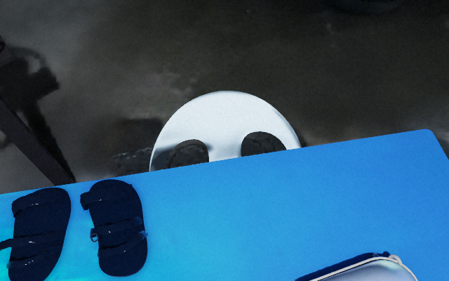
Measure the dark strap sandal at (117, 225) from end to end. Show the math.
True size ≈ 18.9 cm
Opposite edges: (104, 179), (131, 275)
Size in the image = √((131 − 104)² + (275 − 179)²) = 100 px
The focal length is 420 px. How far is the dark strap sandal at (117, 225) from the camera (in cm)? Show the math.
Depth = focal length × true size / size in the image = 420 × 18.9 / 100 = 79.4 cm
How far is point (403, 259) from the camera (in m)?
0.734
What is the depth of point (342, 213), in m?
0.776
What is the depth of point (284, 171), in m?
0.820
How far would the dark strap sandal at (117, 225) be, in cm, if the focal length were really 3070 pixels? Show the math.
Depth = focal length × true size / size in the image = 3070 × 18.9 / 100 = 580.2 cm
